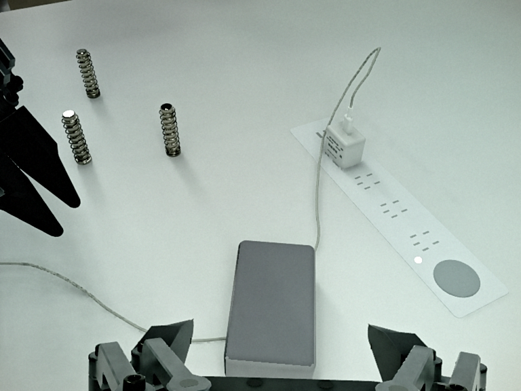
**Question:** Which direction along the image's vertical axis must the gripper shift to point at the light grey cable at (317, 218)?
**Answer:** Up.

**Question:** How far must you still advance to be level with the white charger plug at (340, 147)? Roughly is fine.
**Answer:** 0.24 m.

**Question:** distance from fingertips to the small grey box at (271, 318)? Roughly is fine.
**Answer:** 0.09 m.

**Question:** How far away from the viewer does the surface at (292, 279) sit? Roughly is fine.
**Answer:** 0.34 m.

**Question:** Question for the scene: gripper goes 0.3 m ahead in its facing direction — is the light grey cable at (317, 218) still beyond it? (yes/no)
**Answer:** No.

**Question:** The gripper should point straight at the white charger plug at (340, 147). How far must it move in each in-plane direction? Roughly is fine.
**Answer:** Right 0.07 m, up 0.10 m.

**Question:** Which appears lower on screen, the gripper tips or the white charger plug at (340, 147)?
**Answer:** The gripper tips.

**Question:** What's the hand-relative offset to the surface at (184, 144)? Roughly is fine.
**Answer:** Left 0.09 m, up 0.10 m, forward 0.28 m.

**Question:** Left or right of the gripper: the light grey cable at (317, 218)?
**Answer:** Right.

